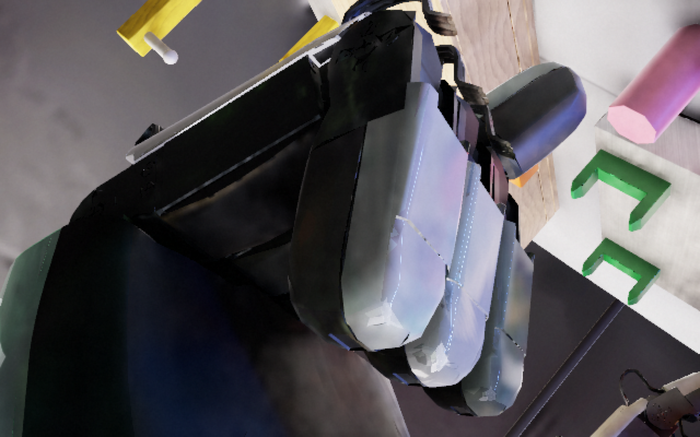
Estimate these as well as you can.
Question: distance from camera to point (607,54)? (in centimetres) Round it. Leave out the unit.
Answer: 25

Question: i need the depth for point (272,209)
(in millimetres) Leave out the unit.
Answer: 94

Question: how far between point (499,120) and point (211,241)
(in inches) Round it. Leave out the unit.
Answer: 3

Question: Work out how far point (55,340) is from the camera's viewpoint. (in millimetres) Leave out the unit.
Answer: 78

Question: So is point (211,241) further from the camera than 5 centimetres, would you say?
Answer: Yes.

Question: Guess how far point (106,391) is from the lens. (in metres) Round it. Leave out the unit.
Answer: 0.07

